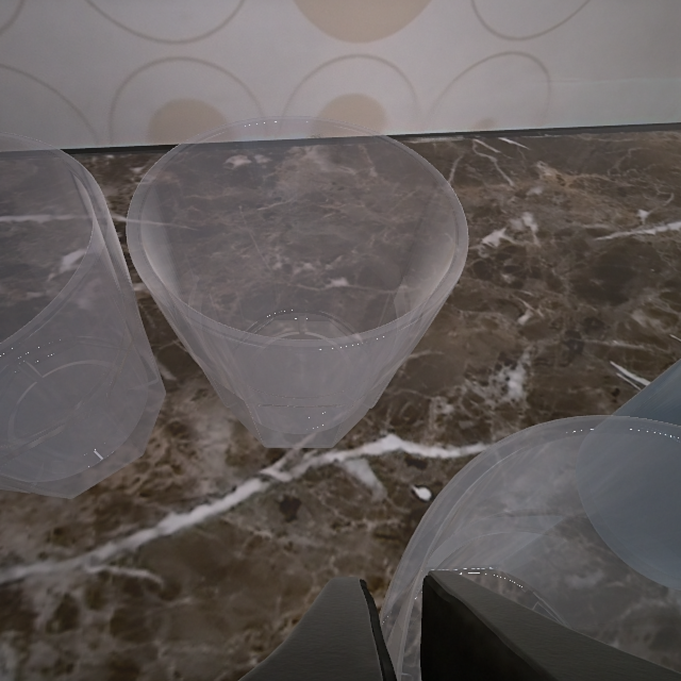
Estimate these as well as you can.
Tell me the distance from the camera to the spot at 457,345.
20 cm.
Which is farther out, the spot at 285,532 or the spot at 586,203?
The spot at 586,203.
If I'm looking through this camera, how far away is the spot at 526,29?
29 cm.
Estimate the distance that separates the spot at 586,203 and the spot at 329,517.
24 cm.
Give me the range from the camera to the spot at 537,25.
29 cm.
